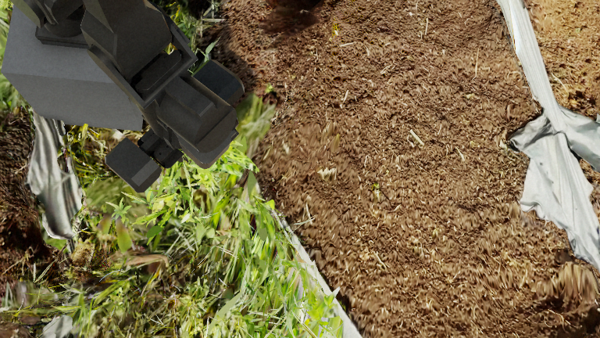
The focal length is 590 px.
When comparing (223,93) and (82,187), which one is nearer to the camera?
(223,93)

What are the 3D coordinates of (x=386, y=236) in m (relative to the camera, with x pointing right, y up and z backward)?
(0.117, -0.091, -0.795)

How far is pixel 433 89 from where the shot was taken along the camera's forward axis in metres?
0.86

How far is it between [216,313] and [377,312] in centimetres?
23.9

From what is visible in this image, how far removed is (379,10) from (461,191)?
29.3 cm

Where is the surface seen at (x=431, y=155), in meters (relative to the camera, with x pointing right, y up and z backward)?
(0.186, 0.019, -0.831)

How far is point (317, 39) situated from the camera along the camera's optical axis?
33.45 inches

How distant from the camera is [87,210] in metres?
0.86

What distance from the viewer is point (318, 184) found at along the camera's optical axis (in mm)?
823

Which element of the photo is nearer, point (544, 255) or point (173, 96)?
point (173, 96)

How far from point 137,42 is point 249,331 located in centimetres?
46.6

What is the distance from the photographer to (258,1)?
0.86 metres

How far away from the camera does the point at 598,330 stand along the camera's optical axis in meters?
0.81

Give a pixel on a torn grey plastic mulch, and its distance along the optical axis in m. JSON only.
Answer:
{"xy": [554, 137], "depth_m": 0.840}

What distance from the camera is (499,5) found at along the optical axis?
0.90m

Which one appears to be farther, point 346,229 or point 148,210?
point 148,210

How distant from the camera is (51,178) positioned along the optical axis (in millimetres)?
825

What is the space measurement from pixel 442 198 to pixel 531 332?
0.720 ft
